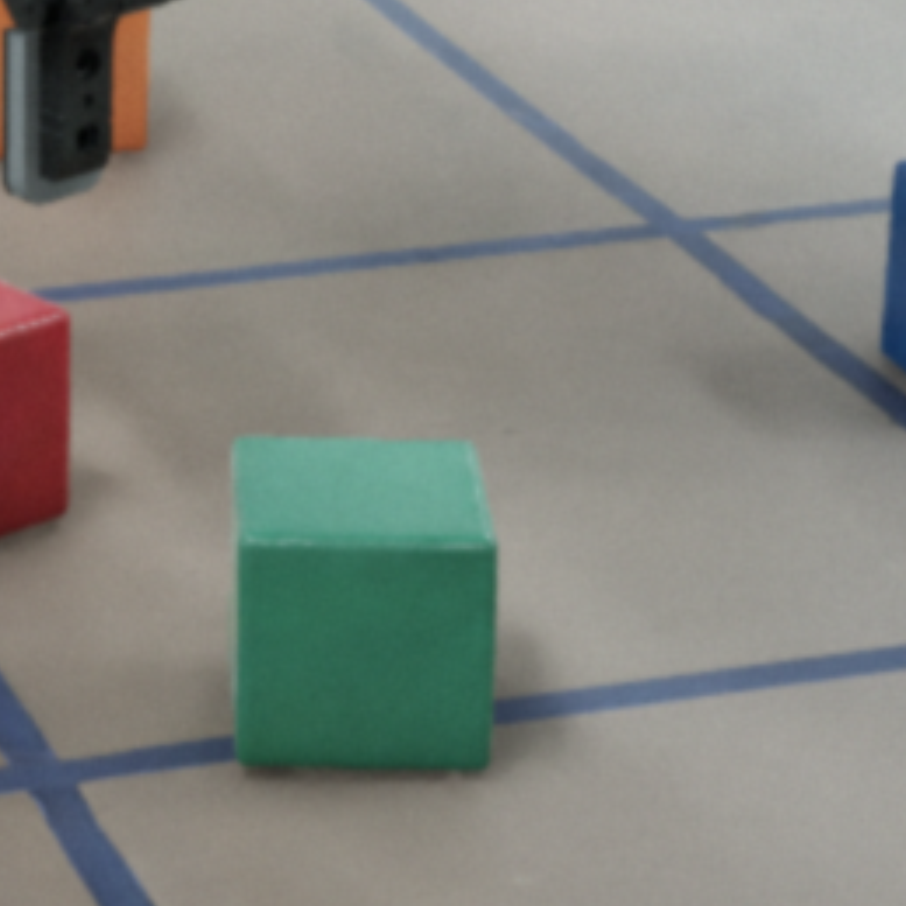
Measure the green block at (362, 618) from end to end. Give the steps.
Real size ≈ 6.7 cm
Edge pixels: (362, 437), (362, 769)
Size in the image = 769 − 437 = 332 px
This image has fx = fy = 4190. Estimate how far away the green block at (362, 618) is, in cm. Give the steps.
Depth = focal length × real size ÷ size in the image = 4190 × 6.7 ÷ 332 = 84.6 cm
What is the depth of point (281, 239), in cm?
108.4
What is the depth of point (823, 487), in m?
0.94
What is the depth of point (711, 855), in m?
0.78
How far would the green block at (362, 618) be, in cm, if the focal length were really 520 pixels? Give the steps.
Depth = focal length × real size ÷ size in the image = 520 × 6.7 ÷ 332 = 10.5 cm
